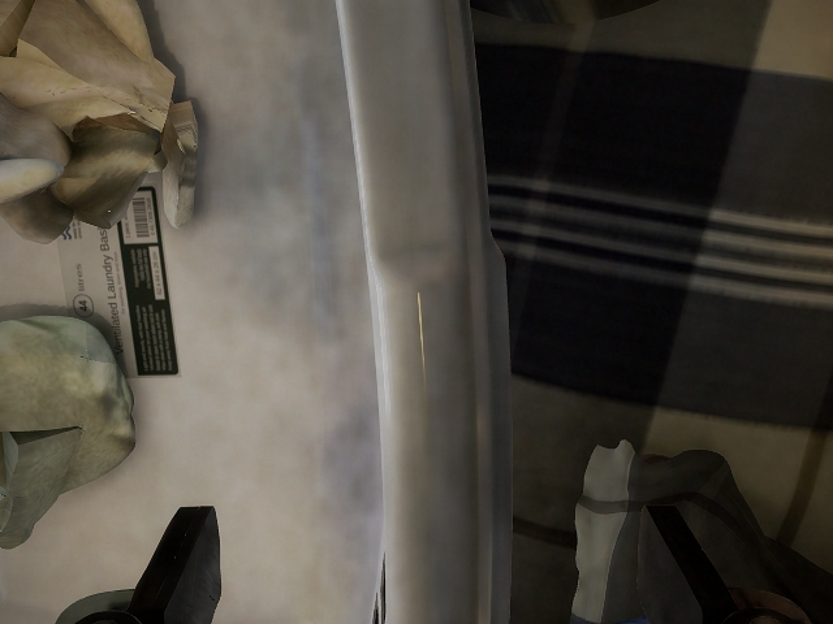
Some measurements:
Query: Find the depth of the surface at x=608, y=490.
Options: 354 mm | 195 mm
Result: 354 mm
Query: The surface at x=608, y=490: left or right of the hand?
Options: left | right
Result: right
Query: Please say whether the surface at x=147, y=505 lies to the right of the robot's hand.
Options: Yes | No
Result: No
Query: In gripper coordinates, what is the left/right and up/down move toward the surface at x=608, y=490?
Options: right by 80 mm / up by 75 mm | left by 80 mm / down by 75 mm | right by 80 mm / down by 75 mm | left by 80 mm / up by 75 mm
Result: right by 80 mm / down by 75 mm
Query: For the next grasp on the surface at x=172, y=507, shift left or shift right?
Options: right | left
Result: left
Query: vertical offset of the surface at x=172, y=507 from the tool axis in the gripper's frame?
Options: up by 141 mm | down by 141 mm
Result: down by 141 mm
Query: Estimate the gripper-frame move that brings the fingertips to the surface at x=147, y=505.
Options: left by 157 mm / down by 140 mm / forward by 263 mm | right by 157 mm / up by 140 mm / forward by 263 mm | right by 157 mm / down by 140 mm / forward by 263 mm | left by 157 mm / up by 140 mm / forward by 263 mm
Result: left by 157 mm / down by 140 mm / forward by 263 mm
